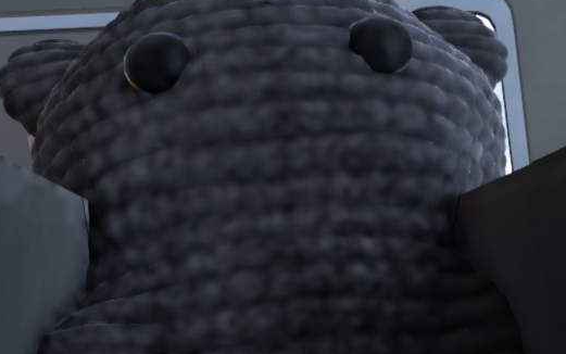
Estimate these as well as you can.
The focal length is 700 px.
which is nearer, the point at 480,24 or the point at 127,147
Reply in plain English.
the point at 127,147
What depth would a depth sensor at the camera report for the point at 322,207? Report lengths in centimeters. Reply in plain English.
That's 6.6 cm.
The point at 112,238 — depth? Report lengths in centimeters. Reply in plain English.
Approximately 6.9 cm.
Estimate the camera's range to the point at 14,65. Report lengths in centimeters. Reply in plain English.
9.8 cm or so.
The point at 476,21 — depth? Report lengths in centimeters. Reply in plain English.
Roughly 10.6 cm.
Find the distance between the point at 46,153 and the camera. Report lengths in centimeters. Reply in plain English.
About 7.8 cm.
